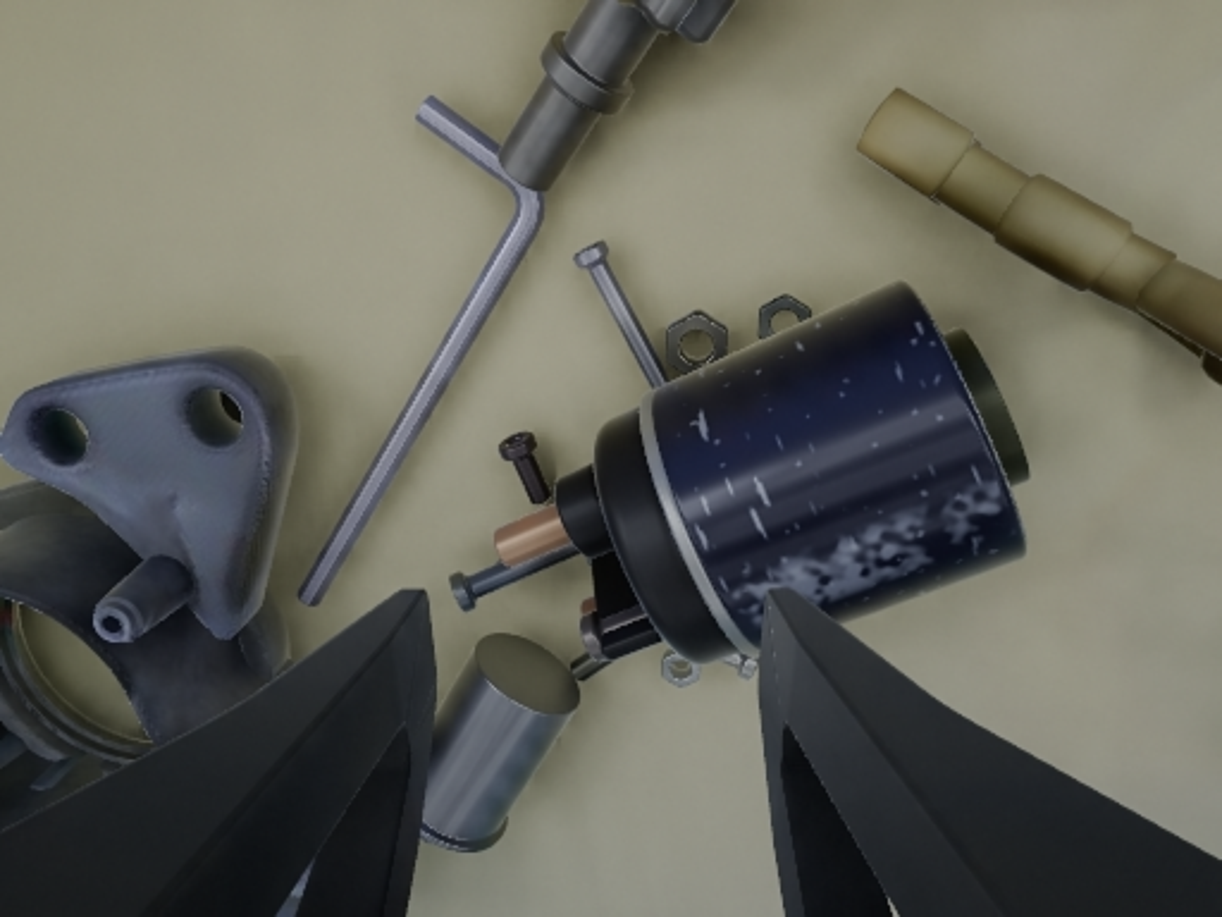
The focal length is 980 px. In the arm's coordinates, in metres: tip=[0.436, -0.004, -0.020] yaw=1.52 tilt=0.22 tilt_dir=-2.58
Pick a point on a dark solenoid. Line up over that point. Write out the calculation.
Dark solenoid: pixel (865, 450)
Spot straight below the gripper: (640, 483)
Error right in the picture ~ 0.033 m
Error up in the picture ~ 0.009 m
Picture right, in the arm's axes = (cos(yaw), sin(yaw)) = (cos(1.52), sin(1.52)) = (0.051, 0.999)
Picture up, in the arm's axes = (-sin(yaw), cos(yaw)) = (-0.999, 0.051)
Move = error right * picture right + error up * picture up = 0.033 * (0.051, 0.999) + 0.009 * (-0.999, 0.051) = (-0.007, 0.033) m
Target = tip + move = (0.436, -0.004) + (-0.007, 0.033) = (0.429, 0.029) m
Distance to move = sqrt((-0.007)**2 + 0.033**2) = 0.034 m
Lined up to begin with (within 0.02 m)? 0.034 >= 0.02, so no
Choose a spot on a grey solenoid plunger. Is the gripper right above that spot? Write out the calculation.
Grey solenoid plunger: pixel (468, 739)
Spot straight below the gripper: (640, 483)
Error right in the picture ~ -0.035 m
Error up in the picture ~ -0.061 m
Picture right, in the arm's axes = (cos(yaw), sin(yaw)) = (cos(1.52), sin(1.52)) = (0.051, 0.999)
Picture up, in the arm's axes = (-sin(yaw), cos(yaw)) = (-0.999, 0.051)
Move = error right * picture right + error up * picture up = -0.035 * (0.051, 0.999) + (-0.061) * (-0.999, 0.051) = (0.059, -0.038) m
Target = tip + move = (0.436, -0.004) + (0.059, -0.038) = (0.495, -0.042) m
Distance to move = sqrt(0.059**2 + (-0.038)**2) = 0.070 m
Lined up (within 0.02 m)? 0.070 >= 0.02, so no
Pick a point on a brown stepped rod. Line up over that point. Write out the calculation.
Brown stepped rod: pixel (1084, 247)
Spot straight below the gripper: (640, 483)
Error right in the picture ~ 0.064 m
Error up in the picture ~ 0.035 m
Picture right, in the arm's axes = (cos(yaw), sin(yaw)) = (cos(1.52), sin(1.52)) = (0.051, 0.999)
Picture up, in the arm's axes = (-sin(yaw), cos(yaw)) = (-0.999, 0.051)
Move = error right * picture right + error up * picture up = 0.064 * (0.051, 0.999) + 0.035 * (-0.999, 0.051) = (-0.032, 0.066) m
Target = tip + move = (0.436, -0.004) + (-0.032, 0.066) = (0.404, 0.062) m
Distance to move = sqrt((-0.032)**2 + 0.066**2) = 0.073 m
Lined up to begin with (within 0.02 m)? 0.073 >= 0.02, so no
